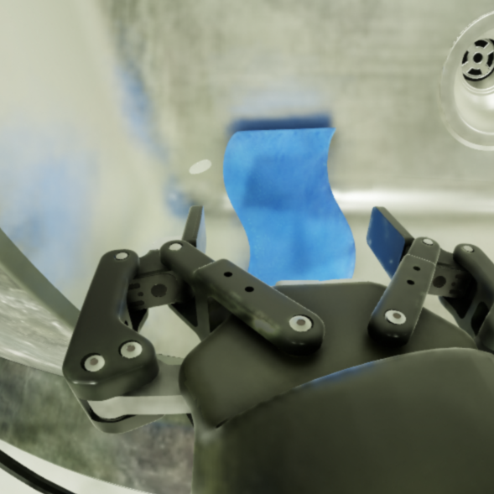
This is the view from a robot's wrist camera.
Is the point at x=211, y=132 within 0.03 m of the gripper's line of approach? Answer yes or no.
No

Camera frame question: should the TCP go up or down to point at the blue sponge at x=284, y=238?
down

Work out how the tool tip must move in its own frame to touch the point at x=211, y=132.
0.043 m to the left, 0.030 m up and 0.067 m forward

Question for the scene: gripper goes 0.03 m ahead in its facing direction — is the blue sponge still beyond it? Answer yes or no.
No

